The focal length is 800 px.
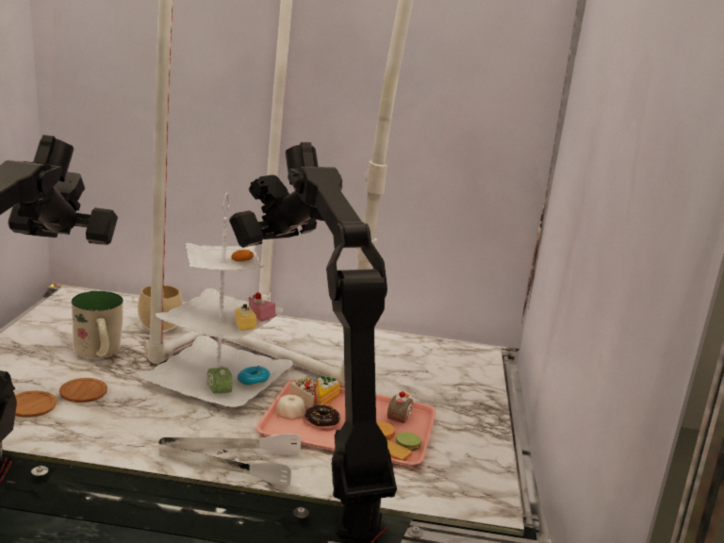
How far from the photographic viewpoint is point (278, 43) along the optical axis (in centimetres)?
176.9

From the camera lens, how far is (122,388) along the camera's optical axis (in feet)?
5.181

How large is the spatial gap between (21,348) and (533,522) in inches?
43.12

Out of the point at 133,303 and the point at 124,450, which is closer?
the point at 124,450

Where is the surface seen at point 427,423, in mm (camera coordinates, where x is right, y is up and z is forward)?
(128, -296, 1565)

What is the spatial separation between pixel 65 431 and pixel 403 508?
610 mm

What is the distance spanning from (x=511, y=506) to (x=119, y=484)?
2.114ft

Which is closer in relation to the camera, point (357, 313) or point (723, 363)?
point (723, 363)

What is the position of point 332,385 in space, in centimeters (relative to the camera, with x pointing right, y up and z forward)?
(-5.9, -22.7, 160.7)

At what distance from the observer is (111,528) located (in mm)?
1194

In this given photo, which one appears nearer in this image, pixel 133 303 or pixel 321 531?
pixel 321 531

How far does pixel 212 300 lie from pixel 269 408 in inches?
11.22

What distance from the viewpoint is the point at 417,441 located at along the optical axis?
1.477 metres

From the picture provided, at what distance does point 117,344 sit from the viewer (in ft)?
5.570

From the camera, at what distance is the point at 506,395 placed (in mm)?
1719

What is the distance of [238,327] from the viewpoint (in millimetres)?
1566

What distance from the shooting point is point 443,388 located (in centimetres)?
171.8
